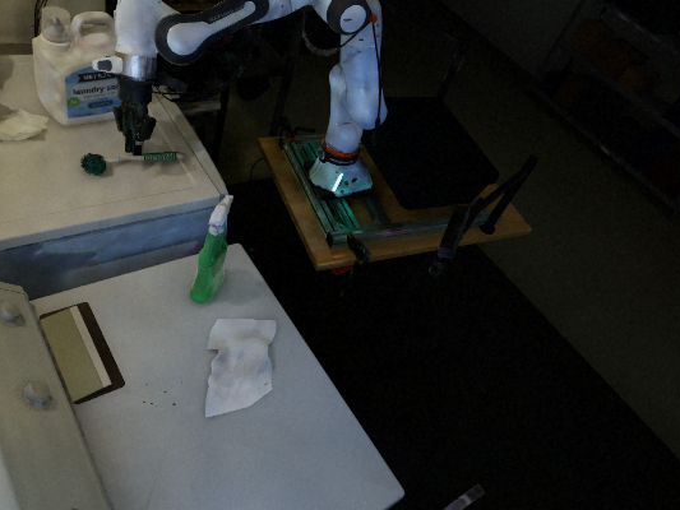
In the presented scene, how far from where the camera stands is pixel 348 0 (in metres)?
1.249

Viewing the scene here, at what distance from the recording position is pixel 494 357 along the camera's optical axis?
2667 mm

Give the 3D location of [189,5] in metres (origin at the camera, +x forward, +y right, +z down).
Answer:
(2.186, -0.604, -1.002)

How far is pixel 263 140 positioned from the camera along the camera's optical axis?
1.986m

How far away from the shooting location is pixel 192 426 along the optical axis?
1.076m

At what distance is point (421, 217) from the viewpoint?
76.65 inches

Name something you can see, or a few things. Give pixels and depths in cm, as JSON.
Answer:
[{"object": "dryer knob", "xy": [36, 398], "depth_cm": 91.5}, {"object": "white cloth", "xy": [241, 349], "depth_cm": 119.8}, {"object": "green spray bottle", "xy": [214, 278], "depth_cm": 124.9}, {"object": "crumpled paper towel", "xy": [27, 125], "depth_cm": 135.5}]

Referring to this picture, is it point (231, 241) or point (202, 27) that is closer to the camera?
point (202, 27)

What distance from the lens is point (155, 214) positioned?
4.331 ft

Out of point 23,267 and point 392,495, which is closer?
point 392,495

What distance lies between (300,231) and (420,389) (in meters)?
1.066

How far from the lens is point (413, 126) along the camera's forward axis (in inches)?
78.23

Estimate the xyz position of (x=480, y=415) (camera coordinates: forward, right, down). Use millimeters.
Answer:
(2417, 628, 715)

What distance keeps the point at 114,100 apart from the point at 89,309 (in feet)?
1.926

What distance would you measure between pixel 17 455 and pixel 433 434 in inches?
69.40

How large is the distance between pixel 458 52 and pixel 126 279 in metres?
1.443

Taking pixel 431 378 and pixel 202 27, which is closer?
pixel 202 27

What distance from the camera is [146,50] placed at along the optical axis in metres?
1.195
